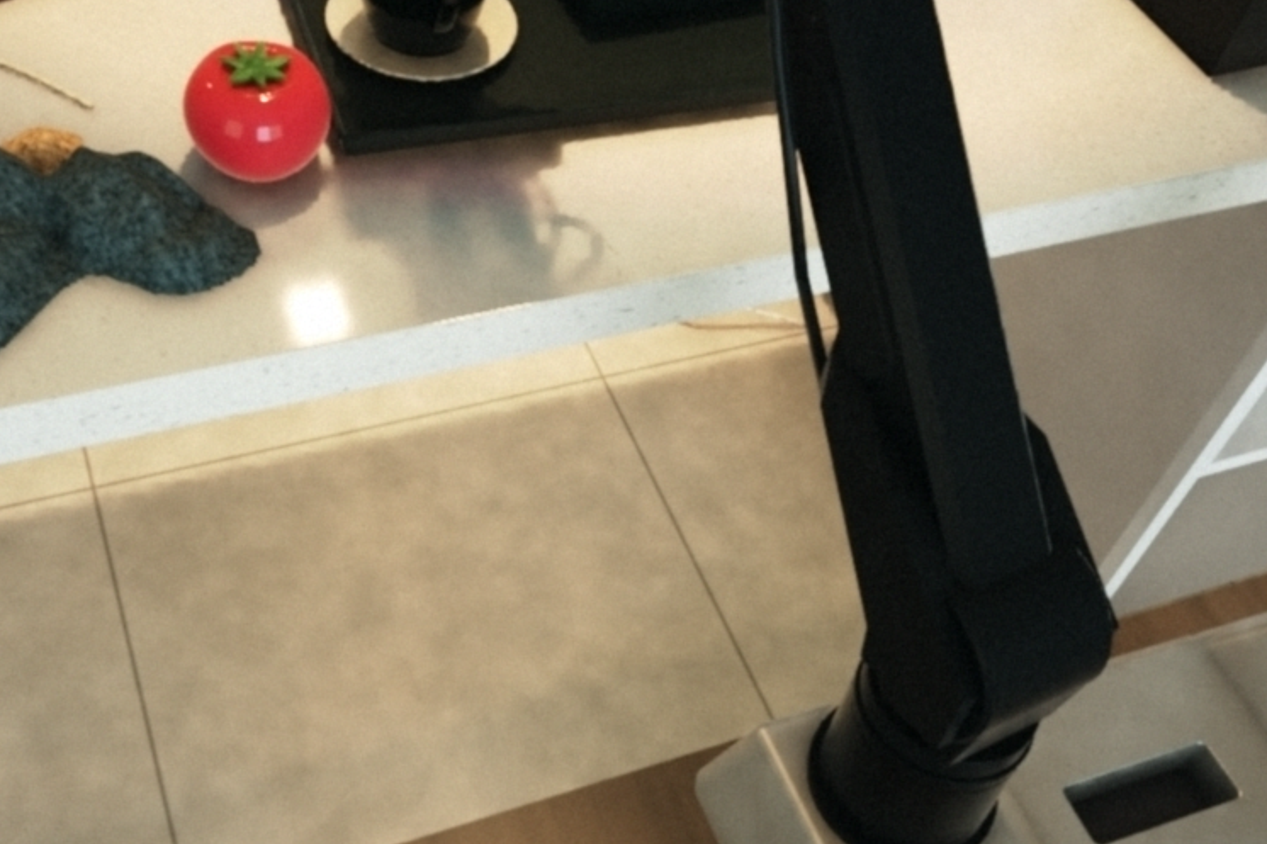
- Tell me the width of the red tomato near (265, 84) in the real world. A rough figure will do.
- Just about 8 cm.
